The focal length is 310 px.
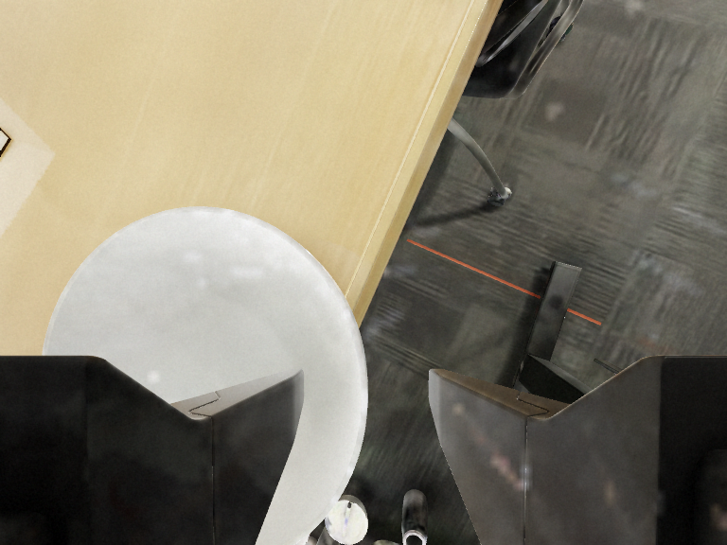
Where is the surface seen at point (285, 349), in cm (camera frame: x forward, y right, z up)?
(20.7, -5.2, -5.1)

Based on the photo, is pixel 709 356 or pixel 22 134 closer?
pixel 709 356

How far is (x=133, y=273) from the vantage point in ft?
0.59

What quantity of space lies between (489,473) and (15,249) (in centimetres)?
37.2

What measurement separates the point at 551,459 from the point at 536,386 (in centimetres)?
87.1

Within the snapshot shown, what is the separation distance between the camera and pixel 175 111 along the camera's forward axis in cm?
22.9

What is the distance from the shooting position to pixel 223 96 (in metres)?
0.22

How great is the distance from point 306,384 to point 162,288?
0.360 ft

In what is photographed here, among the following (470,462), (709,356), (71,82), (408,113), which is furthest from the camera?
(71,82)

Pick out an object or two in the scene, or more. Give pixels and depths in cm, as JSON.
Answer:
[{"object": "dark hollow cylinder", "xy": [417, 515], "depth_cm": 89.1}]

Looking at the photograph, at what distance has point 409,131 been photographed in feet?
0.65

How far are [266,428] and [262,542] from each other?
123 mm

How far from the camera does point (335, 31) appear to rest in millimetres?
206

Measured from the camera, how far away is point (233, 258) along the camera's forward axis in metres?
0.20

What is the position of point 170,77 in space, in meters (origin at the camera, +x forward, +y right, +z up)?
(0.230, -0.141, 0.143)

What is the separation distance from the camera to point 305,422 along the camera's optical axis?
0.20 meters

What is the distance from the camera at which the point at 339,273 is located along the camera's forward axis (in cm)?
20.5

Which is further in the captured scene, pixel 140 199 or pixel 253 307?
pixel 140 199
